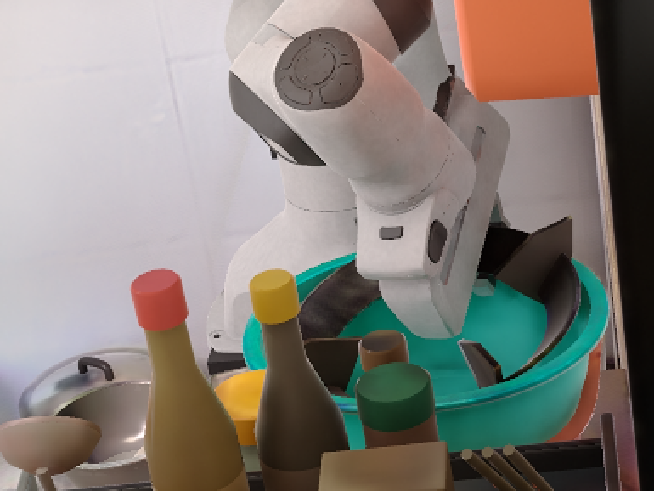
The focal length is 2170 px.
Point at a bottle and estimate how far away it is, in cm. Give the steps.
Pixel: (206, 459)
Opposite edges: (146, 419), (222, 403)
Apparent size = sqrt((222 - 146)^2 + (419 - 403)^2) = 78 px
Real size ≈ 4.7 cm
Distance from the camera = focal length * real size / apparent size = 2170 * 4.7 / 78 = 130.8 cm
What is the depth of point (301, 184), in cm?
199.5
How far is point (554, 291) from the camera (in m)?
1.711
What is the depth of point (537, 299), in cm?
173.5
